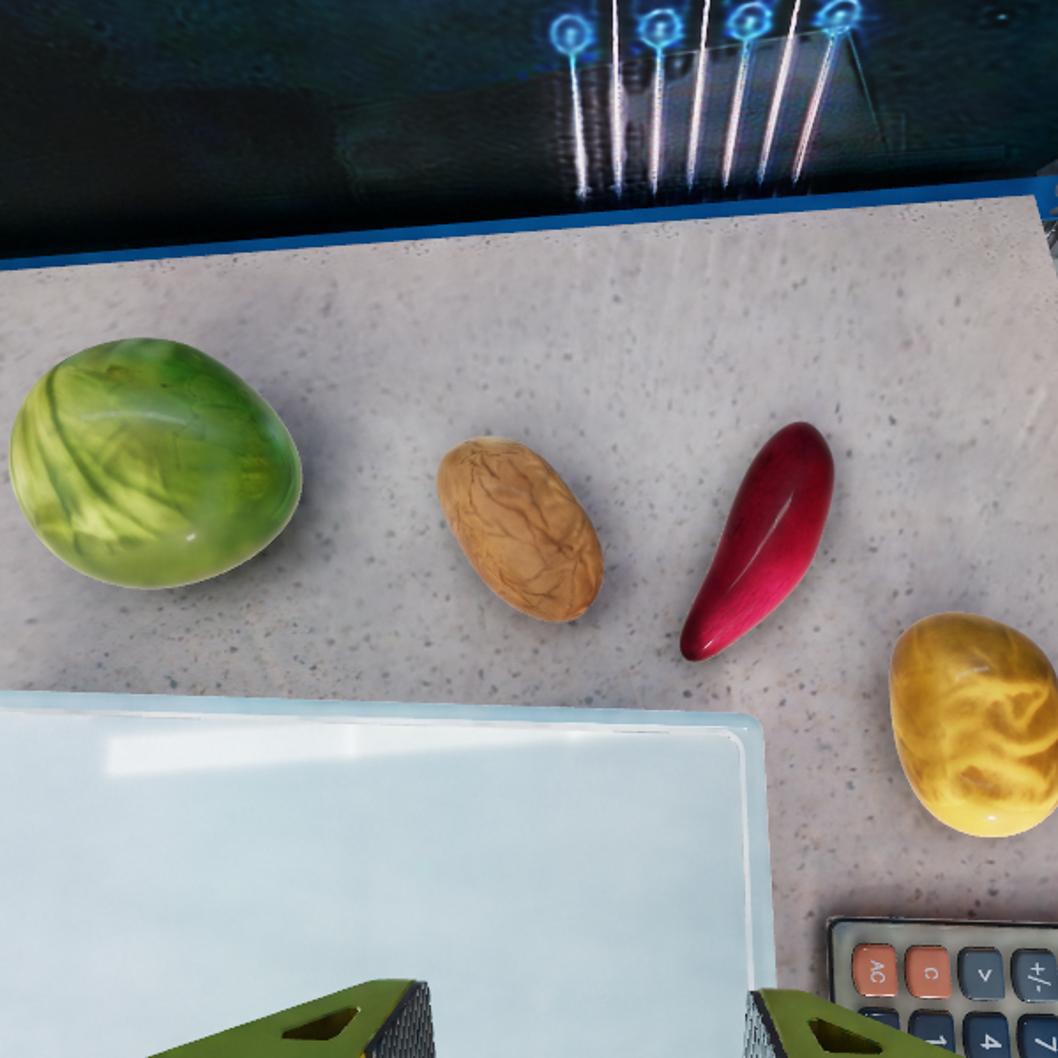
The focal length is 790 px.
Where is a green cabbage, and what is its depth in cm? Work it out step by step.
Pixel: (179, 470)
Edges: (92, 346), (208, 577)
Apparent size = sqrt((208 - 92)^2 + (577 - 346)^2) = 258 px
True size: about 9.3 cm
Depth = focal length * true size / apparent size = 790 * 9.3 / 258 = 28.5 cm
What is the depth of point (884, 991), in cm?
29.1
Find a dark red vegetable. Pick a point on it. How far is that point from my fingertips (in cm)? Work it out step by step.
Where the fingertips would meet: at (586, 1023), depth: about 8.7 cm
Dark red vegetable: at (755, 550), depth: about 31.8 cm
Ahead = object depth - fingertip depth = 31.8 - 8.7 = 23.1 cm
Right of the fingertips: about 5.9 cm
Down from the fingertips: about -7.0 cm
Distance = sqrt(ahead^2 + right^2 + down^2) = sqrt(23.1^2 + 5.9^2 + (-7.0)^2) = 24.8 cm
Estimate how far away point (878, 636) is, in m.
0.345
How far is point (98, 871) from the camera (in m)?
0.227
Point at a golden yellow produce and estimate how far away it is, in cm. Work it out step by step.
Pixel: (989, 756)
Edges: (963, 611), (1000, 836)
Apparent size = sqrt((1000 - 963)^2 + (836 - 611)^2) = 228 px
True size: about 8.4 cm
Depth = focal length * true size / apparent size = 790 * 8.4 / 228 = 29.1 cm
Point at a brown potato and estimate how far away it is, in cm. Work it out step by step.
Pixel: (529, 546)
Edges: (461, 443), (582, 613)
Apparent size = sqrt((582 - 461)^2 + (613 - 443)^2) = 209 px
True size: about 8.7 cm
Depth = focal length * true size / apparent size = 790 * 8.7 / 209 = 32.9 cm
